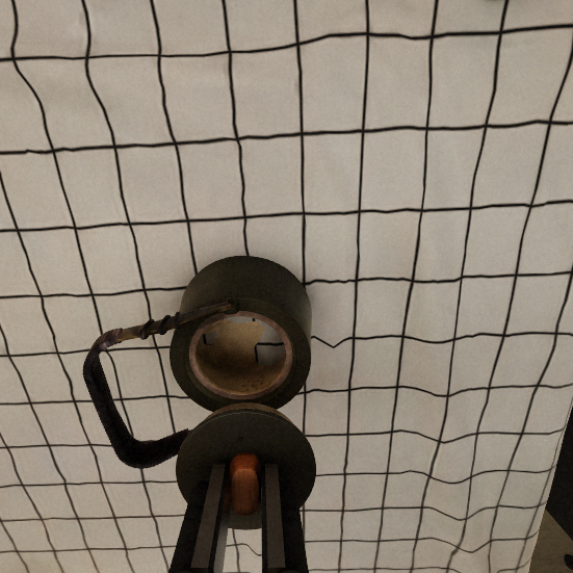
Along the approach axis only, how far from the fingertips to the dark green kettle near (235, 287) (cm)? 5.8
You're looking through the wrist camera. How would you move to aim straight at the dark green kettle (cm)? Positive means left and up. (0.8, 7.2)
